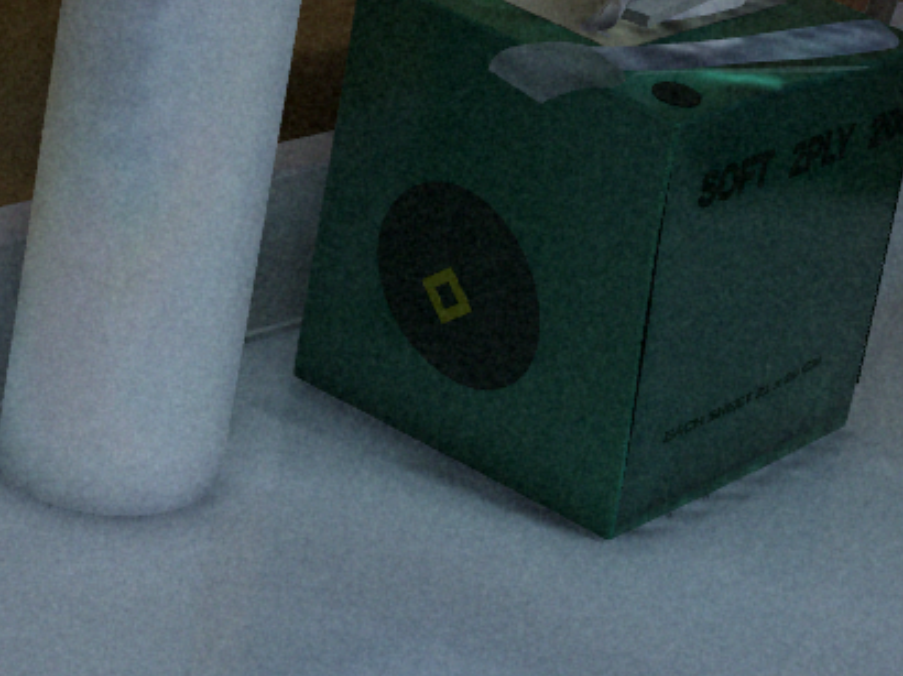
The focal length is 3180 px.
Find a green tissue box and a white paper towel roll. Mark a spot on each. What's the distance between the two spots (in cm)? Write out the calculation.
Green tissue box: at (606, 368), depth ≈ 79.0 cm
White paper towel roll: at (148, 53), depth ≈ 73.1 cm
Offset across the image ≈ 13.4 cm
Depth offset = 79.0 - 73.1 = 5.9 cm
Distance = sqrt(offset across the image^2 + depth offset^2) = sqrt(13.4^2 + 5.9^2) = 14.6 cm
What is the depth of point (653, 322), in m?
0.784
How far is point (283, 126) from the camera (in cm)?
89.7
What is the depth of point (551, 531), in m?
0.800
